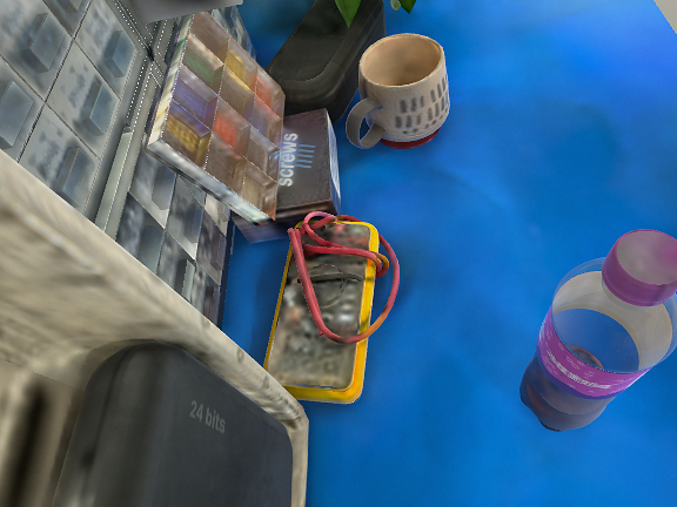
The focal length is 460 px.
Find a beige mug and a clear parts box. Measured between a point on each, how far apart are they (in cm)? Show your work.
Beige mug: at (396, 68), depth ≈ 57.2 cm
Clear parts box: at (220, 107), depth ≈ 44.0 cm
Gap in the image plane ≈ 19.8 cm
Depth gap = 57.2 − 44.0 = 13.2 cm
Total distance = √(gap in the image plane² + depth gap²) = √(19.8² + 13.2²) = 23.8 cm
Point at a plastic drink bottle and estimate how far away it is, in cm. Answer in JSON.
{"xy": [577, 343], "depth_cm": 23.0}
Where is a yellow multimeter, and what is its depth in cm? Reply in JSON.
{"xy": [350, 252], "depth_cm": 42.6}
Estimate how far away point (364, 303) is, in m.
0.421
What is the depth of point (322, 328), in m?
0.396
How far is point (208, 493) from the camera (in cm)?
23.7
